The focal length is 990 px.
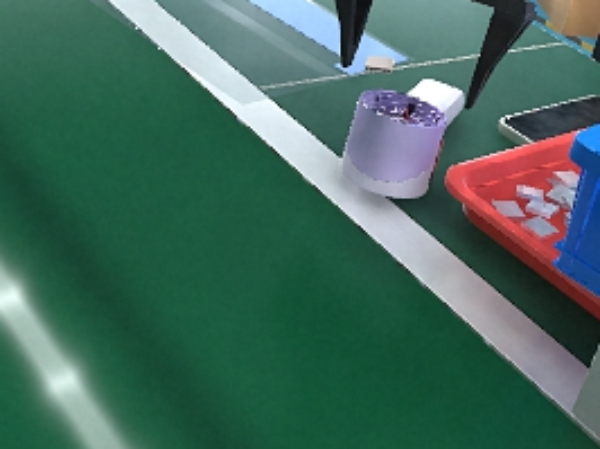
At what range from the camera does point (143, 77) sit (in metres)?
0.79

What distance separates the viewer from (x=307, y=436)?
50.5 cm

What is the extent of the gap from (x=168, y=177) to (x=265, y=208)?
0.231 feet

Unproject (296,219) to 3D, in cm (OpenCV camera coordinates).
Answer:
(-0.2, -0.3, 66.4)

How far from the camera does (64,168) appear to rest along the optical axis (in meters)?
0.67

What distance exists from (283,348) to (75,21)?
16.80 inches

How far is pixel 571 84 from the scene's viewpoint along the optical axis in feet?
3.07

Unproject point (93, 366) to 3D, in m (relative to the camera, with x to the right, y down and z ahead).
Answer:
(-0.105, 0.072, 0.522)

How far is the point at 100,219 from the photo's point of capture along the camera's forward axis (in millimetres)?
627

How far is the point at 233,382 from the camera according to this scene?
528 mm

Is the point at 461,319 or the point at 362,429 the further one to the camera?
the point at 461,319

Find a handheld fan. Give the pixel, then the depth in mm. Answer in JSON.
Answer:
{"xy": [389, 161], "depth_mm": 675}

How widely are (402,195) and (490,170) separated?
0.242ft

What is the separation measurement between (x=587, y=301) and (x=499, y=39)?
176mm

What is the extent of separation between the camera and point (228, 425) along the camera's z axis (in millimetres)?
503

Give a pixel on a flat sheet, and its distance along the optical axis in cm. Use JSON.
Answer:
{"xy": [283, 37], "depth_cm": 90.1}

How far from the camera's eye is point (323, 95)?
819 mm
